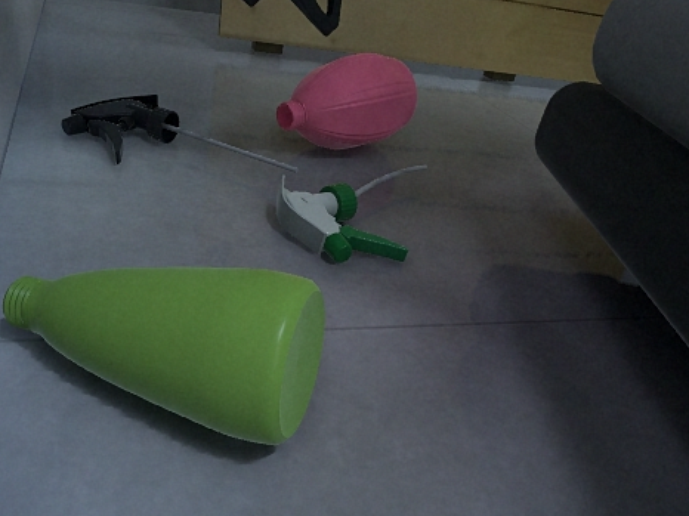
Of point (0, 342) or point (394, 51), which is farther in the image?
point (394, 51)

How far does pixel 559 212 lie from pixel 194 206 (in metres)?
0.329

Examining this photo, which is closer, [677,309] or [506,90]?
[677,309]

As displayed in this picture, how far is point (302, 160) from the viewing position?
0.550m

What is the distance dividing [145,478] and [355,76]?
0.405 m

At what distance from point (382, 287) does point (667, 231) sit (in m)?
0.159

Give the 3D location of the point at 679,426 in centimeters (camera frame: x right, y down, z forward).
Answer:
(17.7, 9.0, 33.2)

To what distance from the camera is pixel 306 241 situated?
16.09 inches

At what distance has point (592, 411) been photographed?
32.7 cm

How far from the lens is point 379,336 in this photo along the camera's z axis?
345mm

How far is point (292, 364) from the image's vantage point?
24.0 cm

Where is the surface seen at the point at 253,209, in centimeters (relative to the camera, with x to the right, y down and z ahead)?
(-6.8, -3.6, 44.8)

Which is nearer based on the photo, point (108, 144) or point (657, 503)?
point (657, 503)

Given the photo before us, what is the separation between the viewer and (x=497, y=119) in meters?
0.800

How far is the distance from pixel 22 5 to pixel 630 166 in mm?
590

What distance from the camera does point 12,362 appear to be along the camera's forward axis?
0.267 metres

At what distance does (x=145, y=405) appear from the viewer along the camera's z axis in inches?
10.34
